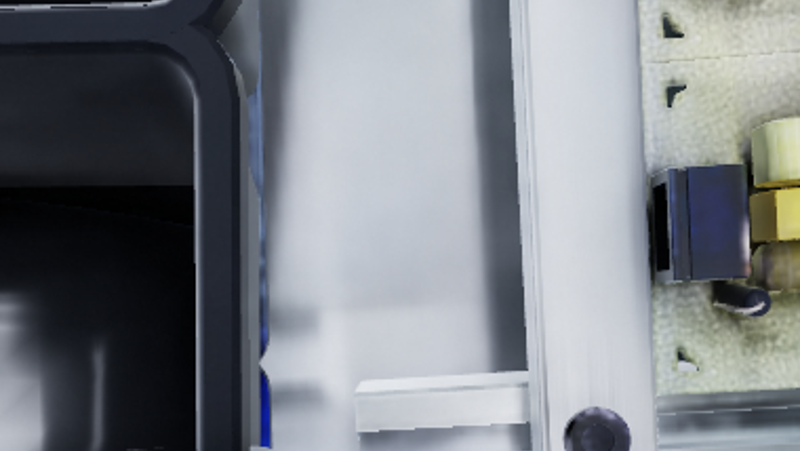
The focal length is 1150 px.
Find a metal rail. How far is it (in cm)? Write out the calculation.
Pixel: (569, 146)
Endpoints: (528, 384), (654, 378)
Apparent size = √((654 − 528)² + (384 − 378)²) = 126 px
True size ≈ 2.5 cm
Depth = focal length × true size / apparent size = 1150 × 2.5 / 126 = 22.8 cm
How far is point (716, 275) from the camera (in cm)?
21.1
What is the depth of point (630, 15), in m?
0.224
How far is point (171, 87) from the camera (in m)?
0.095
